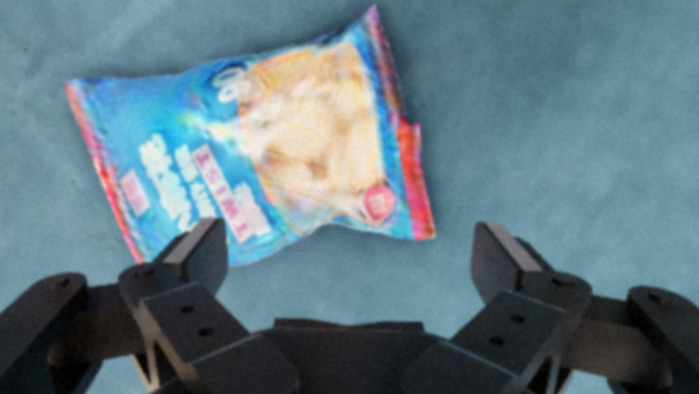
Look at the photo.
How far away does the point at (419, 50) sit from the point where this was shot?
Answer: About 23.3 cm
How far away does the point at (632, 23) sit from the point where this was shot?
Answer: About 23.0 cm
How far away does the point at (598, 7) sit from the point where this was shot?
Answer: About 22.7 cm
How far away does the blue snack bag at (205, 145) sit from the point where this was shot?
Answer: About 20.4 cm
